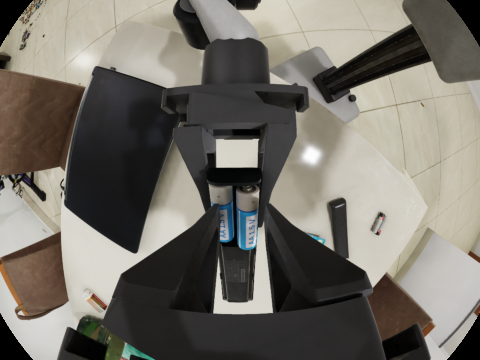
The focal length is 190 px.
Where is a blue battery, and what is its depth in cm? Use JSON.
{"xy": [251, 215], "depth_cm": 11.5}
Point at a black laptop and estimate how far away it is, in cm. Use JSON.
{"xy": [105, 164], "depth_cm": 30.2}
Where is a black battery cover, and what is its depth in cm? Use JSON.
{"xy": [342, 243], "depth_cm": 35.3}
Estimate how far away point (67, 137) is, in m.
0.626
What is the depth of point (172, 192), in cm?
34.3
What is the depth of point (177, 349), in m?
0.029
